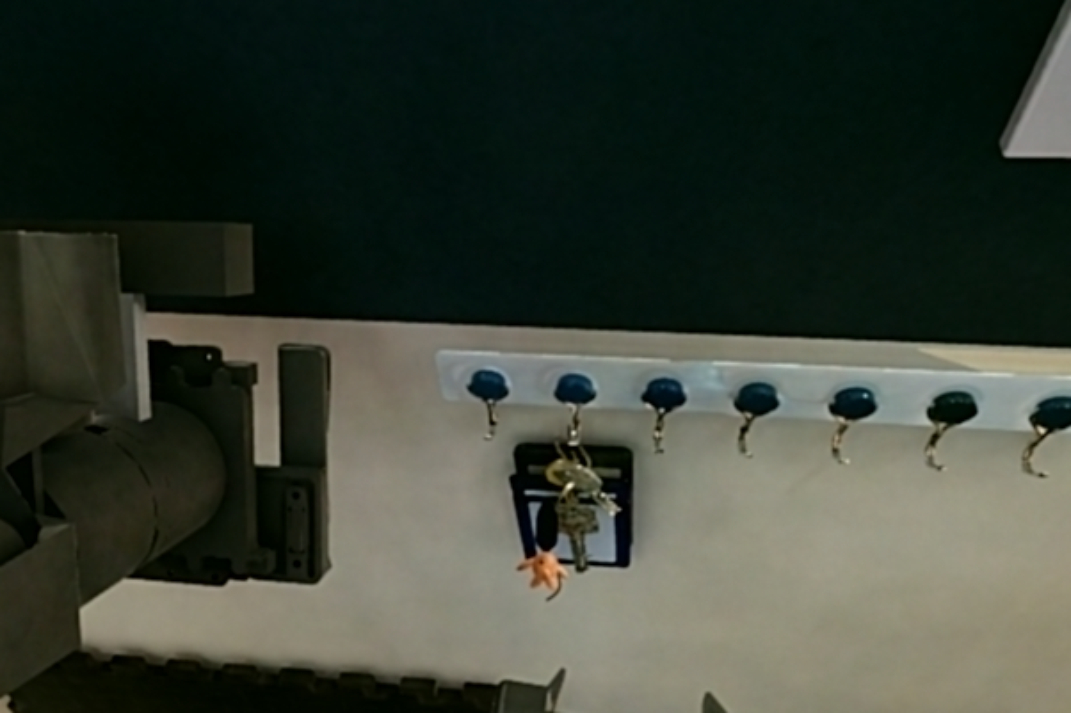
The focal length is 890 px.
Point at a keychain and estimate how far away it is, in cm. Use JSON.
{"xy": [564, 498], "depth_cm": 51.4}
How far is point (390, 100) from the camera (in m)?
0.33
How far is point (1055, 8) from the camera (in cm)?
27.0
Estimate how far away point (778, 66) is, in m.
0.30
